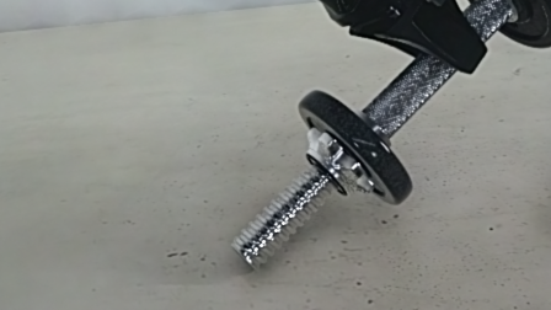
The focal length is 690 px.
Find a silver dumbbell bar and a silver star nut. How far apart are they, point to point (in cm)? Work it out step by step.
Silver dumbbell bar: pixel (300, 196), depth ≈ 42.4 cm
Silver star nut: pixel (342, 169), depth ≈ 42.0 cm
Offset in the image plane ≈ 3.1 cm
Depth offset = 42.4 - 42.0 = 0.4 cm
Total distance = sqrt(offset in the image plane^2 + depth offset^2) = sqrt(3.1^2 + 0.4^2) = 3.1 cm
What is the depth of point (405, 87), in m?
0.442
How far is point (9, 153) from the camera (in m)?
0.609
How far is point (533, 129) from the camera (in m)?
0.540
